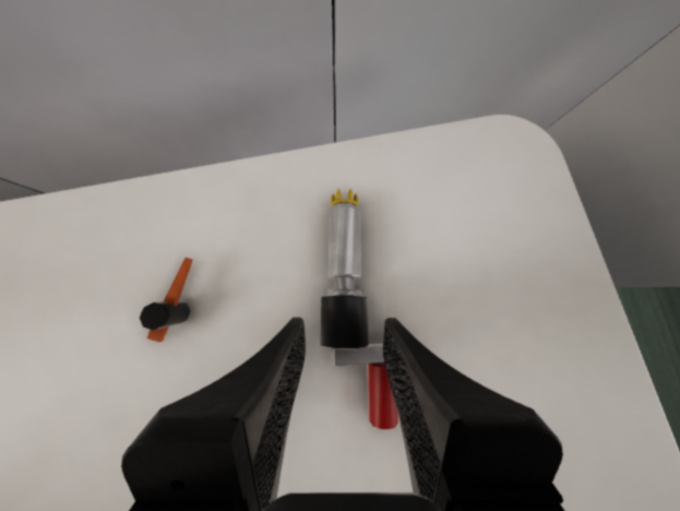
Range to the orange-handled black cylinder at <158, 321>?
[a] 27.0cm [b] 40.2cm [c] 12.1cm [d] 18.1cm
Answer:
c
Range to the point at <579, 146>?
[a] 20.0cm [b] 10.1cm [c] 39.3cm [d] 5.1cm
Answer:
c
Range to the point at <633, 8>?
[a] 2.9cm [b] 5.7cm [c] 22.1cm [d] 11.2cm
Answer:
c
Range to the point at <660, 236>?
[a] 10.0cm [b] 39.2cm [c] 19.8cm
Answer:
b
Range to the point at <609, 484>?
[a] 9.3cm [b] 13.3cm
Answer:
b
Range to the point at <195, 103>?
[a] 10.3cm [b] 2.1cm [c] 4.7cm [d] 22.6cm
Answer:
d
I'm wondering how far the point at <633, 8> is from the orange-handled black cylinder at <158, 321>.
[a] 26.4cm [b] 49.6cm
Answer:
b
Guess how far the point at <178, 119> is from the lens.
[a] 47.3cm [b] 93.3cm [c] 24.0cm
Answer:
c
